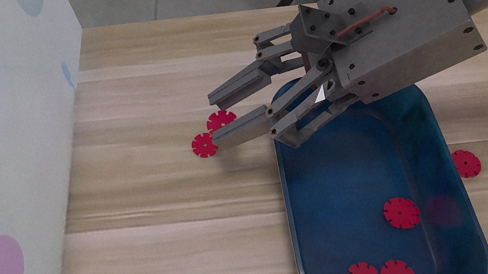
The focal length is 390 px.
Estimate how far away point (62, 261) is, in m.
0.407
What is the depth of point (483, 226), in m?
0.400
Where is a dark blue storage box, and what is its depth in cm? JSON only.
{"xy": [393, 157], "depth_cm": 43.7}
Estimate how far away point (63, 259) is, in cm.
40.9
